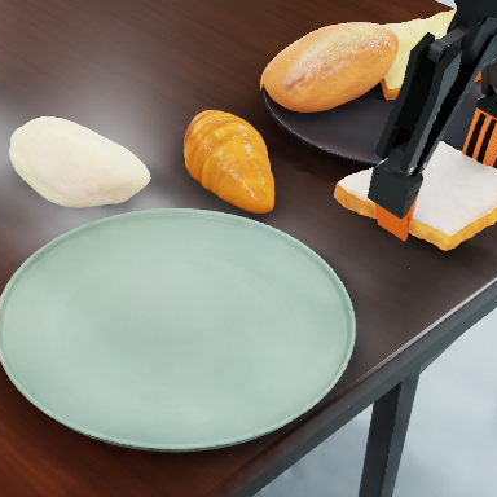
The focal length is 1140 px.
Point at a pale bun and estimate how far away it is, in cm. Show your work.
Pixel: (99, 165)
Edge pixels: (11, 136), (131, 196)
Apparent span = sqrt((131 - 11)^2 + (196 - 136)^2) = 134 px
True span: about 11.8 cm
Distance from the camera = focal length * true span / apparent span = 1140 * 11.8 / 134 = 100.4 cm
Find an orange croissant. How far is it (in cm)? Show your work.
Pixel: (216, 137)
Edge pixels: (213, 193), (255, 129)
Apparent span = sqrt((255 - 213)^2 + (193 - 129)^2) = 77 px
True span: about 6.9 cm
Distance from the camera = focal length * true span / apparent span = 1140 * 6.9 / 77 = 102.2 cm
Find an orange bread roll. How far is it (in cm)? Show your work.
Pixel: (313, 60)
Edge pixels: (270, 97), (395, 34)
Apparent span = sqrt((395 - 270)^2 + (97 - 34)^2) = 140 px
True span: about 13.9 cm
Distance from the camera = focal length * true span / apparent span = 1140 * 13.9 / 140 = 113.2 cm
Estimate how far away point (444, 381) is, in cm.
189.8
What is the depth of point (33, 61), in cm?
115.3
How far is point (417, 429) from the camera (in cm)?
180.8
